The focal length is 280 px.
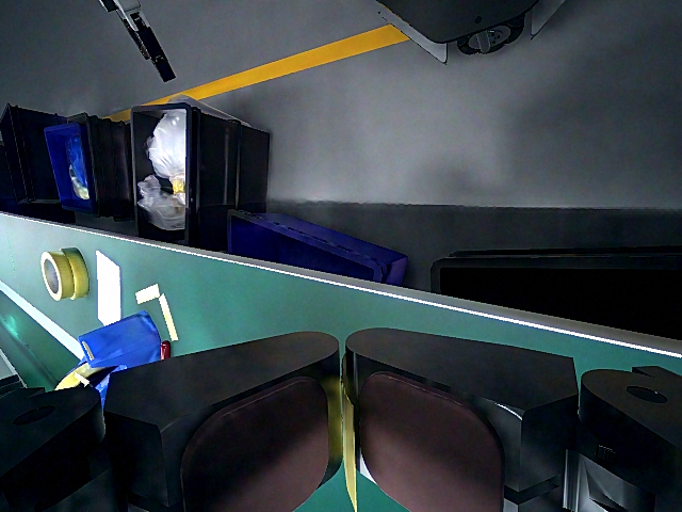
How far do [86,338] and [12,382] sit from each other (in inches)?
57.04

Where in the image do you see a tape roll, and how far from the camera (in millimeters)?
[59, 262], 568 millimeters

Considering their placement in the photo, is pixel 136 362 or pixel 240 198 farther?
pixel 240 198

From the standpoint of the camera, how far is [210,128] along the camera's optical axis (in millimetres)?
1027

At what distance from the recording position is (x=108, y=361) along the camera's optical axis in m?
0.407

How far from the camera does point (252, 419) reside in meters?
0.055

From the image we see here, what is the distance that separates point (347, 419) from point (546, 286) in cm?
90.7

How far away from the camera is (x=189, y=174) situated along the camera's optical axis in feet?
3.222

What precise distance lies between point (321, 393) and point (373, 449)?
0.062ft

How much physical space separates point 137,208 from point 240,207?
438 mm

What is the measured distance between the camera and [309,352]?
0.240 feet

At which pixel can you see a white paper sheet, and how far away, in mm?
[111,291], 537 mm

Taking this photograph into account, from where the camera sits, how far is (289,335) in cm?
8.5

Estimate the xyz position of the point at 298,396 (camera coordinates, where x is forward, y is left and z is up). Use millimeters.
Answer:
(62, 9, -31)

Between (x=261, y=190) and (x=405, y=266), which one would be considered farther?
(x=261, y=190)

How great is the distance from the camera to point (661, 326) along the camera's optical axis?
2.188ft

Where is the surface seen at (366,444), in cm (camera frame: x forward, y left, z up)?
(6.9, -0.6, -4.6)

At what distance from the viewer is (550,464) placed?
52 millimetres
